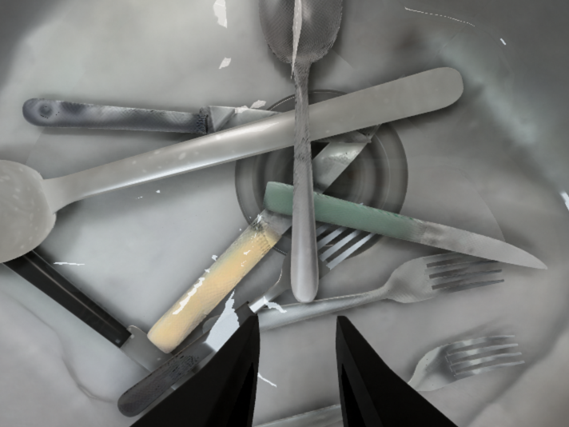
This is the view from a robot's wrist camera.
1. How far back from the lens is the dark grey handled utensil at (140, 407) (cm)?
The camera is 17.3 centimeters from the dark grey handled utensil at (140, 407).
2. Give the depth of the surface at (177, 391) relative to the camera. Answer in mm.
Somewhere near 62 millimeters.
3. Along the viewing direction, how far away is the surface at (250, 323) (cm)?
Approximately 9.6 centimeters.
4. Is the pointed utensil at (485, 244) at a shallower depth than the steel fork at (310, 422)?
Yep.
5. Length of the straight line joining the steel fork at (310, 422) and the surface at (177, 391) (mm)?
Approximately 153 millimeters.
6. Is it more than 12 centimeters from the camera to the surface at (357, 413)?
Nope.
